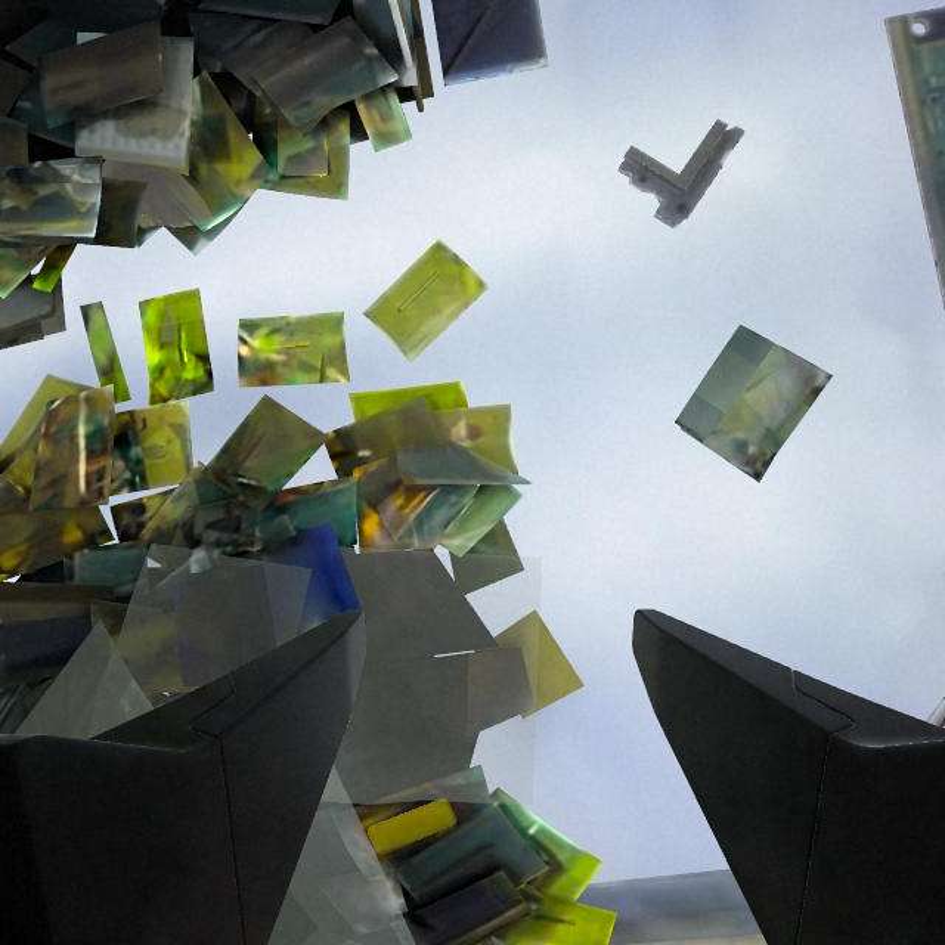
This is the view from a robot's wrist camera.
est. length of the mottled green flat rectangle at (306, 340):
0.043 metres.
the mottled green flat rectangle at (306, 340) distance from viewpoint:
0.181 metres.
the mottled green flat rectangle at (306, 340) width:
0.027 metres.
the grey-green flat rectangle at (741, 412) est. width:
0.036 metres.
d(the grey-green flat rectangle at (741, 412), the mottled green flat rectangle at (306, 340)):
0.164 metres.
